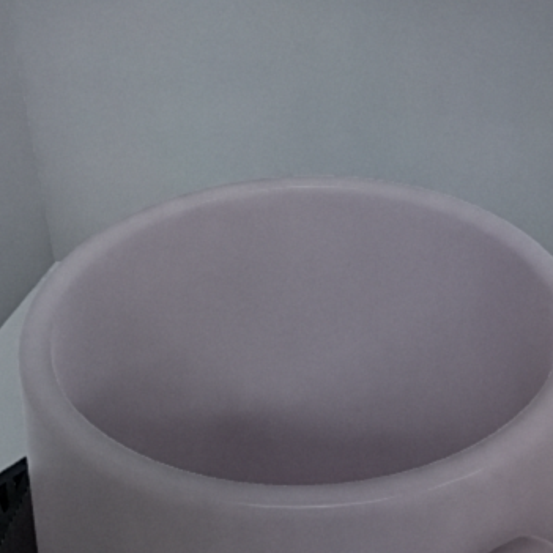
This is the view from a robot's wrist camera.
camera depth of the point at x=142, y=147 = 31.5 cm
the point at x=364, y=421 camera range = 17.7 cm
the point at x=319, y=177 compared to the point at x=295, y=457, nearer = The point at x=319, y=177
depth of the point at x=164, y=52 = 29.5 cm
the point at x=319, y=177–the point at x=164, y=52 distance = 16.3 cm
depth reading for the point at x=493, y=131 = 28.3 cm
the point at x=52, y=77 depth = 30.9 cm
